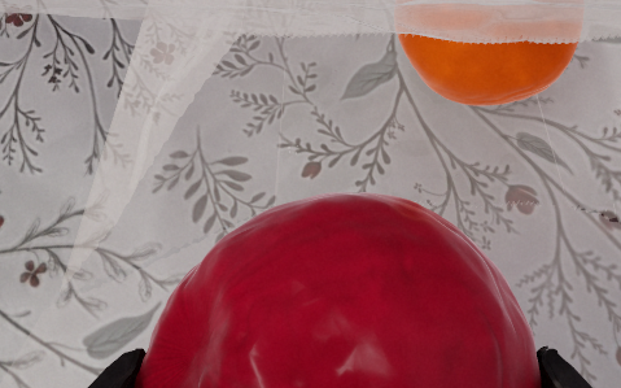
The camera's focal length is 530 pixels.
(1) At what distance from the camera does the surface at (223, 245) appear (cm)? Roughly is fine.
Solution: Roughly 9 centimeters
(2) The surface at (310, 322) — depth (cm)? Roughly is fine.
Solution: Roughly 8 centimeters
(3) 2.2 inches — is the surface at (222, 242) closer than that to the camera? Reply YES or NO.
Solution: NO
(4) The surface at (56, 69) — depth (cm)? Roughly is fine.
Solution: Roughly 29 centimeters
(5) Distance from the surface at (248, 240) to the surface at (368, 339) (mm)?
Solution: Roughly 28 millimeters
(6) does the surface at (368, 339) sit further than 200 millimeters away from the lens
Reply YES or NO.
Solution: NO
